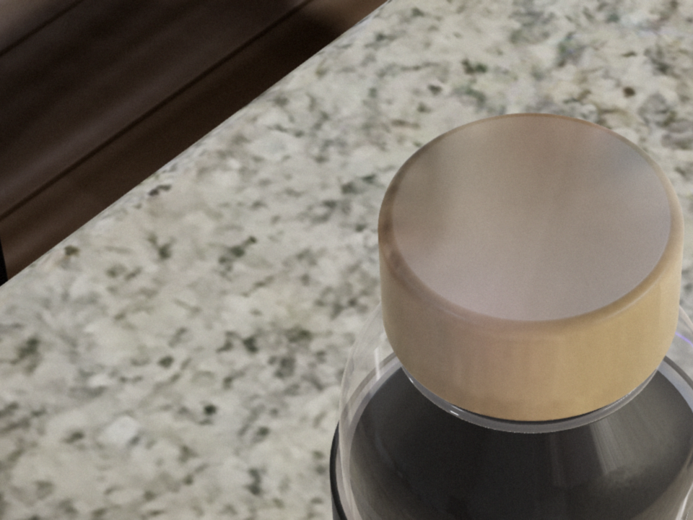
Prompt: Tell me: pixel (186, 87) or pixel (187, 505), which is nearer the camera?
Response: Pixel (187, 505).

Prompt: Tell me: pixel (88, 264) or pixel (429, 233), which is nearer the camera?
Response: Pixel (429, 233).

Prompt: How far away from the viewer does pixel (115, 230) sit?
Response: 77.7 centimeters.

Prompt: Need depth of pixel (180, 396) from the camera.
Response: 73.7 centimeters.

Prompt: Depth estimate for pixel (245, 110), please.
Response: 80.7 centimeters.

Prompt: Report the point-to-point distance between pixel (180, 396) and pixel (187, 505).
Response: 3.6 centimeters.

